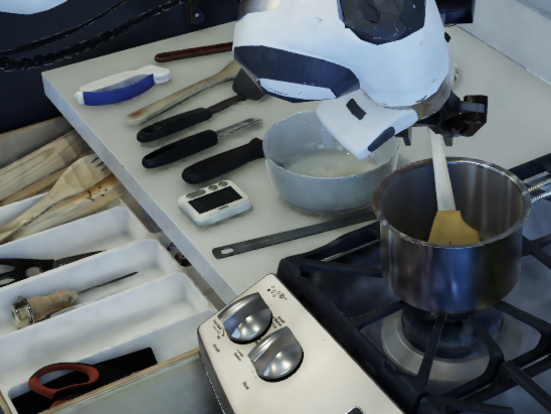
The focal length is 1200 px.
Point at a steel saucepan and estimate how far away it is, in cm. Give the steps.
Location: (411, 220)
Edge pixels: (503, 168), (505, 297)
Span in pixels = √((505 − 503)² + (297 − 168)²) = 129 px
True span ≈ 14.4 cm
Distance from the camera = focal length × true span / span in pixels = 1200 × 14.4 / 129 = 134.0 cm
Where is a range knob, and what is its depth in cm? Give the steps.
Location: (239, 317)
Edge pixels: (226, 331), (269, 308)
Span in pixels = √((269 − 226)² + (331 − 308)²) = 49 px
True span ≈ 5.2 cm
Distance from the camera = focal length × true span / span in pixels = 1200 × 5.2 / 49 = 127.3 cm
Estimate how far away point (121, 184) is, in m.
1.764
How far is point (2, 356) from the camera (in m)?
1.491
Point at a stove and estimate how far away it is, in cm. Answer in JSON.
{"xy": [399, 389], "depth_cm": 120.3}
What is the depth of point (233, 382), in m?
1.265
